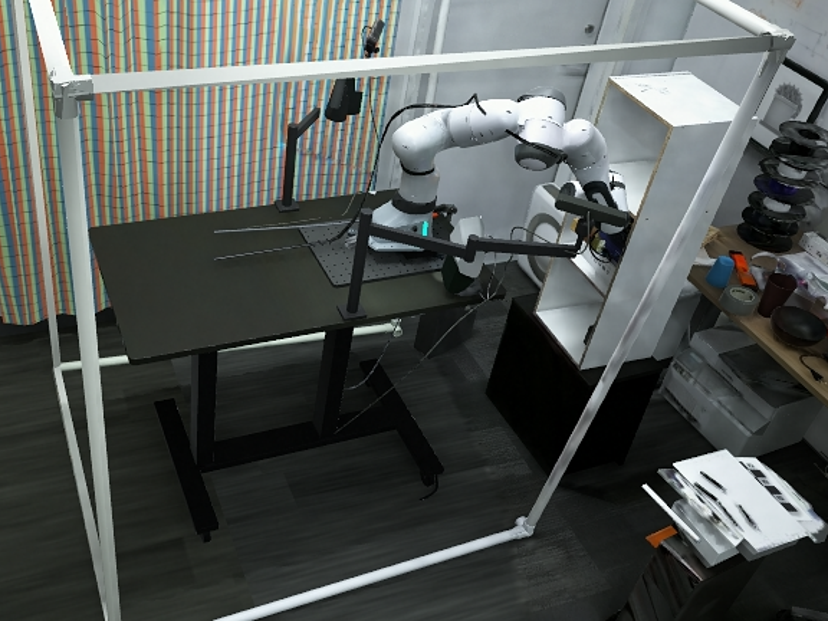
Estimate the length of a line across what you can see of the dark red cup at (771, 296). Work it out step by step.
Actual size ~ 14.9 cm
Opposite edges: (759, 313), (787, 275)
Apparent size = sqrt((787 - 759)**2 + (313 - 275)**2) = 47 px
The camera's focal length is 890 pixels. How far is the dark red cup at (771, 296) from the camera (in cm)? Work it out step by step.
Distance = focal length * actual size / apparent size = 890 * 14.9 / 47 = 282.1 cm
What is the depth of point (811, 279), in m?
2.920
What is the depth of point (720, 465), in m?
2.491
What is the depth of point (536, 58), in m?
1.583
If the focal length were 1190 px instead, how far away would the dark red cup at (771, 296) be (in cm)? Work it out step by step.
Distance = focal length * actual size / apparent size = 1190 * 14.9 / 47 = 377.3 cm
